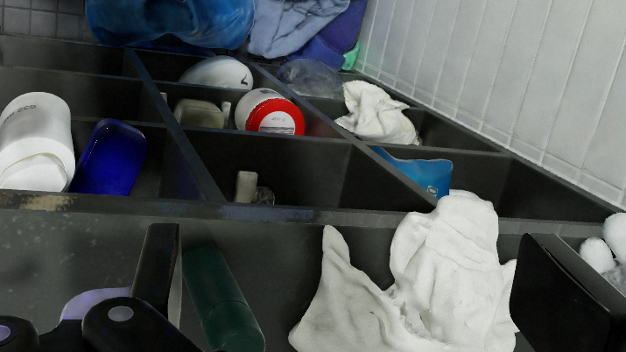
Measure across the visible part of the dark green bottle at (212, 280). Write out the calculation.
Physical size ≈ 3.7 cm
Edges: (188, 291), (231, 273)
Size in the image = √((231 - 188)² + (291 - 273)²) = 47 px
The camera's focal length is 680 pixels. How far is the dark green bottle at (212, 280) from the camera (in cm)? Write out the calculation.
Distance = focal length × physical size / size in the image = 680 × 3.7 / 47 = 53.5 cm
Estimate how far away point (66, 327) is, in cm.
11.6
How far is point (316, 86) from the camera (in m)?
1.400
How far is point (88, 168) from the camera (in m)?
0.814
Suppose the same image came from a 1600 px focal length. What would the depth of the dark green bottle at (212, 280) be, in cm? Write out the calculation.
Distance = focal length × physical size / size in the image = 1600 × 3.7 / 47 = 126.0 cm
